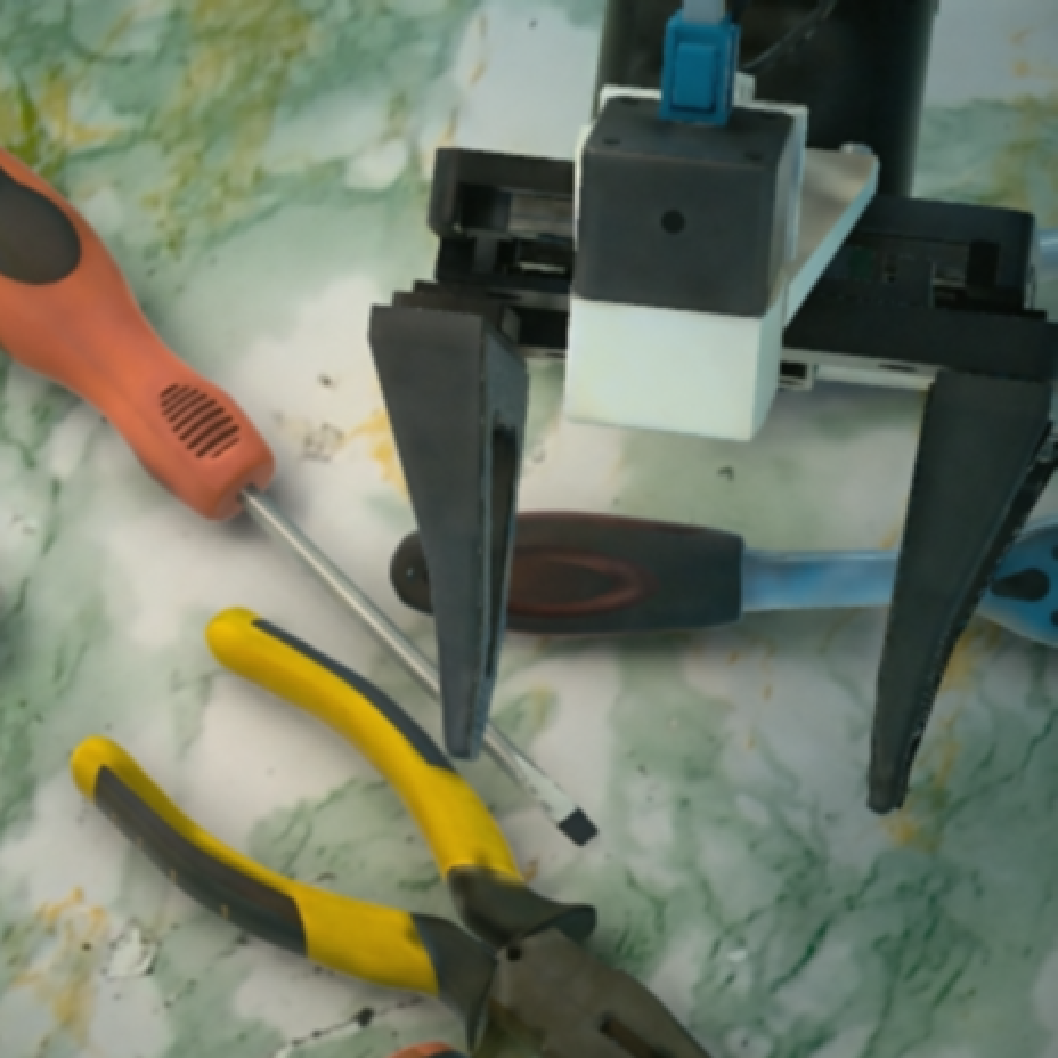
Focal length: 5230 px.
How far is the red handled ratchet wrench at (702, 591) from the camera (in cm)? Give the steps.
Real size ≈ 2.0 cm
Opposite edges: (702, 527), (702, 628)
Size in the image = 628 - 527 = 101 px
Distance from the camera = focal length * real size / size in the image = 5230 * 2.0 / 101 = 103.6 cm
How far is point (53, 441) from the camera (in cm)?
104.9
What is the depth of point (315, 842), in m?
0.996
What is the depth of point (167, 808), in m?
0.984
